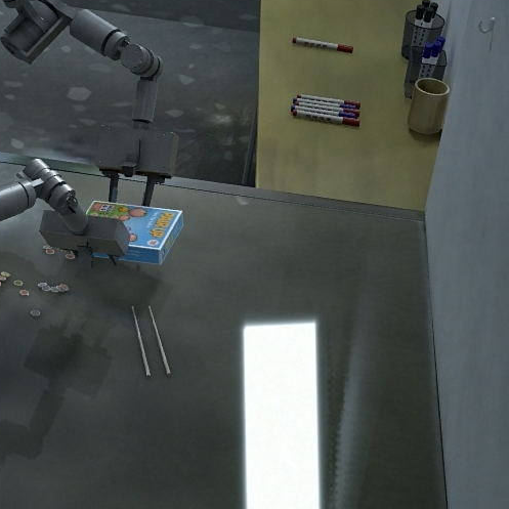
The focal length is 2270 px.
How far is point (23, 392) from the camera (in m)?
4.06
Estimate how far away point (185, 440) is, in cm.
400.1
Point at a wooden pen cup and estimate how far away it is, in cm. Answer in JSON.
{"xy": [436, 93], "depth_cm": 509.8}
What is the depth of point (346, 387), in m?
4.19
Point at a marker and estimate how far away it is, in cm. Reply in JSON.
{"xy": [316, 115], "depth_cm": 506.5}
